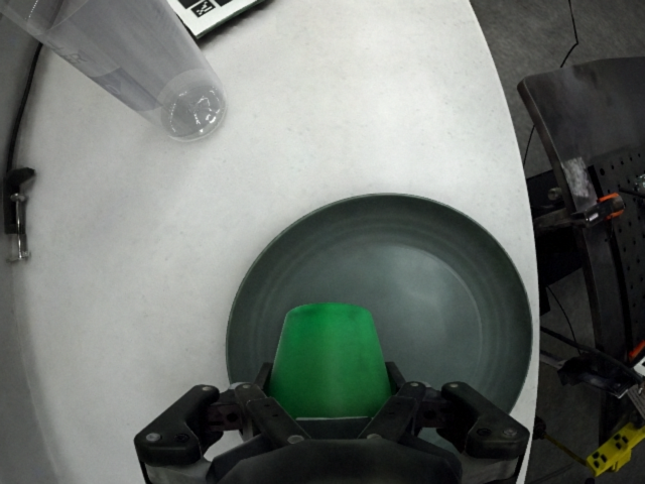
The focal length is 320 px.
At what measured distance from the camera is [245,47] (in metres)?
0.287

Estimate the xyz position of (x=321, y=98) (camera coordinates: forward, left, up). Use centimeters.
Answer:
(27.9, 0.0, 13.2)

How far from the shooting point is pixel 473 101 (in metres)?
0.271

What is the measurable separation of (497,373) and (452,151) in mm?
203

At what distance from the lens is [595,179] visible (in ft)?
0.946

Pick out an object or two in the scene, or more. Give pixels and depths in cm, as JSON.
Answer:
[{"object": "black clamp", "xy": [13, 199], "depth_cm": 27.4}]

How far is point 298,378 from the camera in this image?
145 millimetres

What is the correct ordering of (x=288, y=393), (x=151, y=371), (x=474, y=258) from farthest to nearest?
(x=151, y=371)
(x=474, y=258)
(x=288, y=393)

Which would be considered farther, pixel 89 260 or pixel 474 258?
pixel 89 260

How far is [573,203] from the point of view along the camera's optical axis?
0.296m

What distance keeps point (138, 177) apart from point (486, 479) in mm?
348

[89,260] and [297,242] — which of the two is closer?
[297,242]

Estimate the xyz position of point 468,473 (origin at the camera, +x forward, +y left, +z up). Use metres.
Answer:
(0.081, -0.049, -0.077)

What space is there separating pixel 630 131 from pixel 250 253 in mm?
531

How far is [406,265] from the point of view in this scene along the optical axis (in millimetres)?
259

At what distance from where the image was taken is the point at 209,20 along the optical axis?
0.267 metres

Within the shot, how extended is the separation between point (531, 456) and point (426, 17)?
1.653 m

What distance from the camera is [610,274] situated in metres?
0.287
